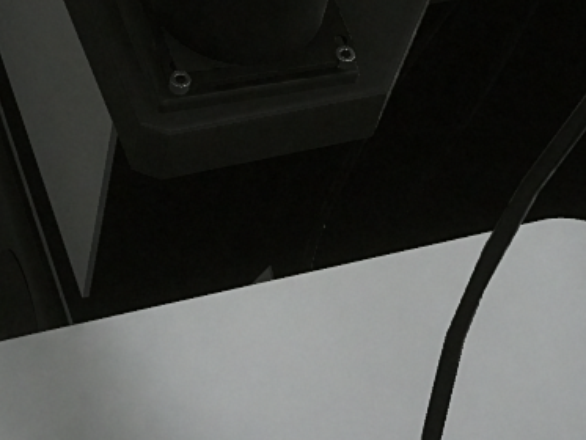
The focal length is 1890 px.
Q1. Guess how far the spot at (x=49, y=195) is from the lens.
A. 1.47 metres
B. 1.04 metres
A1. A

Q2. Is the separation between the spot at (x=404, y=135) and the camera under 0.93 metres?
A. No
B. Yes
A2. A

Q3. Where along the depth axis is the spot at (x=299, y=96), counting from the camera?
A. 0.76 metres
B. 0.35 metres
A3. A

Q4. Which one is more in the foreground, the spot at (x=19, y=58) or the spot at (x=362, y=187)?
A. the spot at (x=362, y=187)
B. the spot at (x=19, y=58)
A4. A

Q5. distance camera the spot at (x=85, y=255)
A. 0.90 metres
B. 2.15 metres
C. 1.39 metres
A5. C

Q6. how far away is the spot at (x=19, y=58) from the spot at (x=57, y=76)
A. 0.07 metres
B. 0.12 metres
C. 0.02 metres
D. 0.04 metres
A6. B

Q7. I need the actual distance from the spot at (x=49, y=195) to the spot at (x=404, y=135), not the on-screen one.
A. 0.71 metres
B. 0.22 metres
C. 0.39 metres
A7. C

